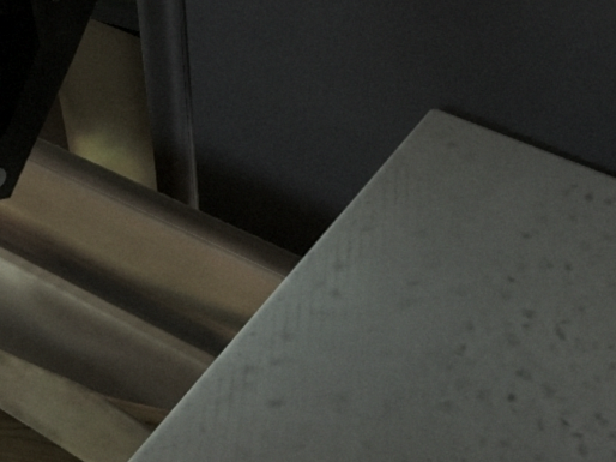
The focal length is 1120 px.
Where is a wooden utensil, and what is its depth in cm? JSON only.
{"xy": [70, 415], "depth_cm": 43.0}
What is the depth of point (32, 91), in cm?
25.2
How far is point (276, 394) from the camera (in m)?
0.312
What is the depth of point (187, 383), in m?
0.470
